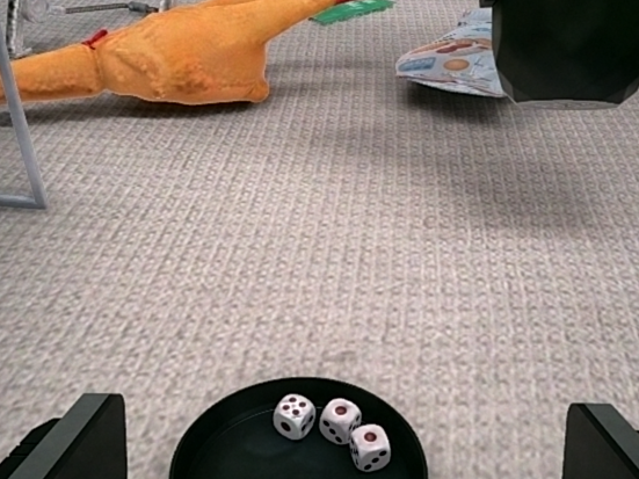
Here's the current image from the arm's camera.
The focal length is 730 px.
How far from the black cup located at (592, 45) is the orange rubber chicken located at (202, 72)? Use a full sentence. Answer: Measured point to point, the orange rubber chicken located at (202, 72) and the black cup located at (592, 45) are 254 millimetres apart.
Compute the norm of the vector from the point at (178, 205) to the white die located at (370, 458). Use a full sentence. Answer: The Euclidean distance from the point at (178, 205) to the white die located at (370, 458) measures 206 millimetres.
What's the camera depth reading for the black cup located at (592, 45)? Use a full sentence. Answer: The black cup located at (592, 45) is at a depth of 306 millimetres.
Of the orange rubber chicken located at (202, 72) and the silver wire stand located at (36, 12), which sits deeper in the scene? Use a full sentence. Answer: When the orange rubber chicken located at (202, 72) and the silver wire stand located at (36, 12) are compared by camera distance, the farther is the silver wire stand.
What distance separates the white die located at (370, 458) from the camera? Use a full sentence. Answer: From where the picture was taken, the white die located at (370, 458) is about 240 millimetres away.
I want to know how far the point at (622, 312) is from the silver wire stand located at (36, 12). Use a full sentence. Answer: Between the point at (622, 312) and the silver wire stand located at (36, 12), the distance is 484 millimetres.
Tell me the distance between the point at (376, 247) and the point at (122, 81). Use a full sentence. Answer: The vector from the point at (376, 247) to the point at (122, 81) has a length of 216 millimetres.
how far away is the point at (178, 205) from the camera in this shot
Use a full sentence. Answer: Measured from the camera, the point at (178, 205) is 400 millimetres away.
